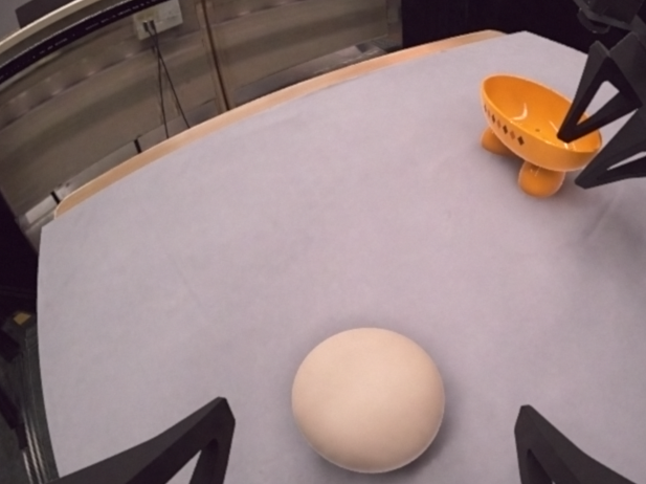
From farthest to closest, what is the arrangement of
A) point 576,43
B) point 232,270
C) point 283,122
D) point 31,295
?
point 576,43, point 31,295, point 283,122, point 232,270

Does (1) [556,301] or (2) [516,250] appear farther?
(2) [516,250]

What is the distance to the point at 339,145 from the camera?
333mm

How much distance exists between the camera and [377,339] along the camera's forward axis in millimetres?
161

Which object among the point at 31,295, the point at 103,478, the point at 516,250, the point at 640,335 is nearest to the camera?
the point at 103,478

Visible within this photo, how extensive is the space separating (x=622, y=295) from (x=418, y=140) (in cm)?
21.8

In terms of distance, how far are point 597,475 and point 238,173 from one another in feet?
1.062

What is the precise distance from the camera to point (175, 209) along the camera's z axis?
307 mm

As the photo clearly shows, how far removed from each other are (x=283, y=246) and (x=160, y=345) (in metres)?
0.107

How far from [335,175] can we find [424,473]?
0.228 m

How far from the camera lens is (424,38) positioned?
1359 millimetres

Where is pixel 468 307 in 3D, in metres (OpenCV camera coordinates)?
(0.084, 0.039, 0.204)

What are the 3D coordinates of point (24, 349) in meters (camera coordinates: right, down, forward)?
(-0.968, 0.342, 0.901)

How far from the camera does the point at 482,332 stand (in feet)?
0.627

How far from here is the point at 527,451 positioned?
0.090m

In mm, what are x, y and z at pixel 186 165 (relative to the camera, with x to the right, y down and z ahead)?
(-138, -73, 351)

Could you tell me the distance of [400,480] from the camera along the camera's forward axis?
149mm

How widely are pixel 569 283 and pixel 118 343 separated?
11.79 inches

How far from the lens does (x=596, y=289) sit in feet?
0.624

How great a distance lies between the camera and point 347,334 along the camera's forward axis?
16.9 centimetres

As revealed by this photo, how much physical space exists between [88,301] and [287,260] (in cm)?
16.6

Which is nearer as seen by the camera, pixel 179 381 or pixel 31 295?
pixel 179 381

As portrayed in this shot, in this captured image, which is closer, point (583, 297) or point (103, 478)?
point (103, 478)
